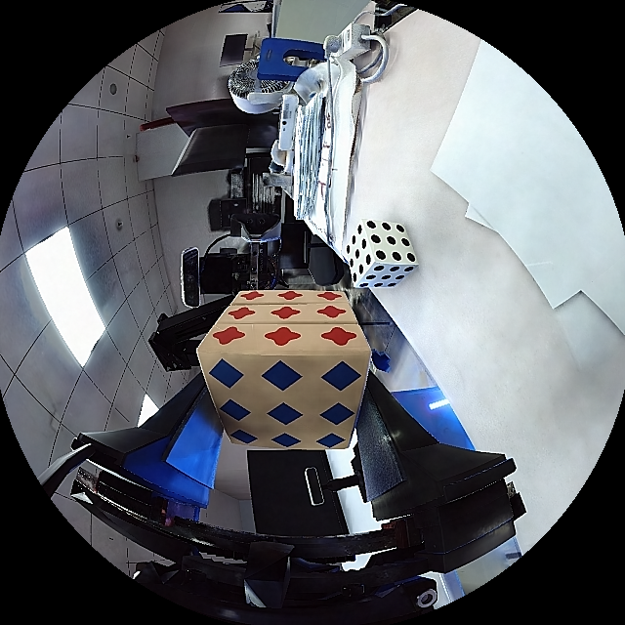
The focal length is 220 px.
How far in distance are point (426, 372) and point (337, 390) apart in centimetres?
134.7

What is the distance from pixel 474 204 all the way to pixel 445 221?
1.52 inches

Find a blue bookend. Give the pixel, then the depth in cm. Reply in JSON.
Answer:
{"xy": [275, 67], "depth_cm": 31.5}

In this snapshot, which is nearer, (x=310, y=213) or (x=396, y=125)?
(x=396, y=125)

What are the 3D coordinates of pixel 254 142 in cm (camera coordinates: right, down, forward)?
(-37.8, -110.8, 111.0)

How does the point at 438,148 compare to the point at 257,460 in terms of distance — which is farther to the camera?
the point at 257,460

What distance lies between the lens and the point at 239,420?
79 millimetres

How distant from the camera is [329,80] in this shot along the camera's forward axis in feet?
0.789

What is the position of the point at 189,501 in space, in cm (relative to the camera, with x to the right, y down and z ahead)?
(-4.7, 7.2, 5.3)

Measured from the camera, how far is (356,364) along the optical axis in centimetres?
6.8

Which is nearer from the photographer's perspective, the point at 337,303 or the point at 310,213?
the point at 337,303

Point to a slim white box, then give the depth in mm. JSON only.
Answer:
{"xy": [288, 128], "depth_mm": 433}

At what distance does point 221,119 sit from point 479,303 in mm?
1263

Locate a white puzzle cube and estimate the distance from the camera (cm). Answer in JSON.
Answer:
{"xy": [392, 252], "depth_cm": 21.1}

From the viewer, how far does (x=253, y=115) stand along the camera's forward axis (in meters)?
0.748

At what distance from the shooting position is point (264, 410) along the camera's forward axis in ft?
0.249

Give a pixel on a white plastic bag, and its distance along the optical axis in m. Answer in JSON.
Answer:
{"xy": [349, 124], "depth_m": 0.284}

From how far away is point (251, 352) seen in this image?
6.5cm

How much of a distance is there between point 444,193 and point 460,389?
18.0 cm

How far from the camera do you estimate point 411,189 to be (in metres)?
0.206

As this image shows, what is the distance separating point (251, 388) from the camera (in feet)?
0.232
